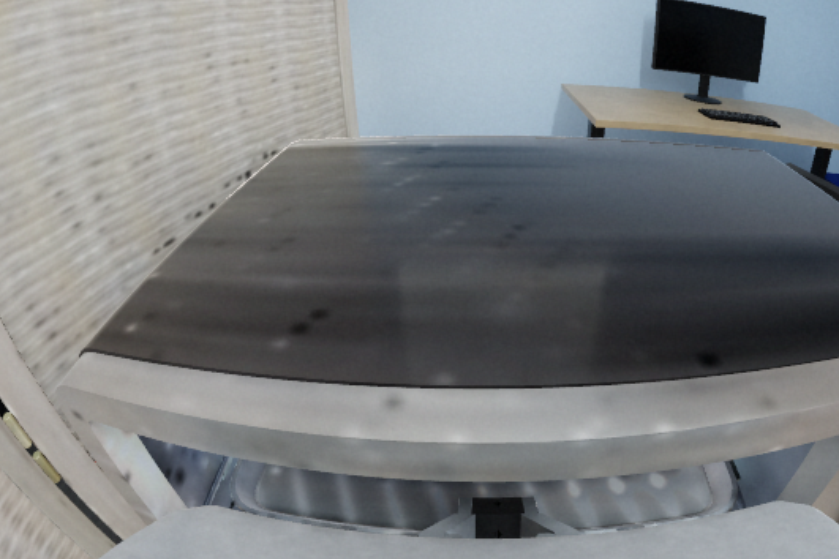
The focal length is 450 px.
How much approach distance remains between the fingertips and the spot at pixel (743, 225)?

The remaining forward travel before the fingers are even with the spot at pixel (743, 225) is 1.5 inches.

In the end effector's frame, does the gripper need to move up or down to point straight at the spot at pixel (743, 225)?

For pointing at the spot at pixel (743, 225), the required vertical shift in the gripper's frame is up.

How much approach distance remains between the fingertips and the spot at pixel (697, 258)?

The remaining forward travel before the fingers are even with the spot at pixel (697, 258) is 0.5 inches.

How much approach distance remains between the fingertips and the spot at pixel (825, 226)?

The remaining forward travel before the fingers are even with the spot at pixel (825, 226) is 1.6 inches.

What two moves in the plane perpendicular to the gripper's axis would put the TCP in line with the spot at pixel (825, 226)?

To center the spot at pixel (825, 226) on the tool axis, the gripper moves 7.5 inches right and 4.7 inches up.

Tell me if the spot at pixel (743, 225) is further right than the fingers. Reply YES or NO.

YES

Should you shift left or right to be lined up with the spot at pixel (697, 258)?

To center on the spot at pixel (697, 258), the arm must translate right.

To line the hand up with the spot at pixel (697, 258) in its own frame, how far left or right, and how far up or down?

To center the spot at pixel (697, 258) on the tool axis, the gripper moves 3.4 inches right and 4.0 inches up.

